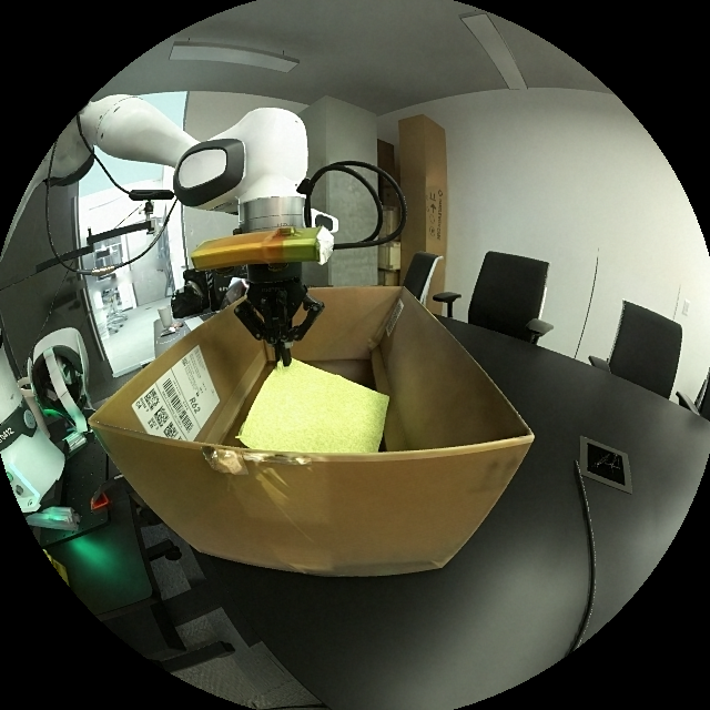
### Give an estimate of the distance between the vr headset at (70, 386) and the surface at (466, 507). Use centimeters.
75.4 cm

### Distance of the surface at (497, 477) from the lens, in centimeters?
14.3 cm

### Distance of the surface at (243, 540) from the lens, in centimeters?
19.2 cm

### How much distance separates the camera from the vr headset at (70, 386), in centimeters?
31.1 cm

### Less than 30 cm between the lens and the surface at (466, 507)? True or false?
true

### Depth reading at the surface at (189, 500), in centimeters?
16.0 cm

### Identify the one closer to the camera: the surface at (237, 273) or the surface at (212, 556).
the surface at (212, 556)

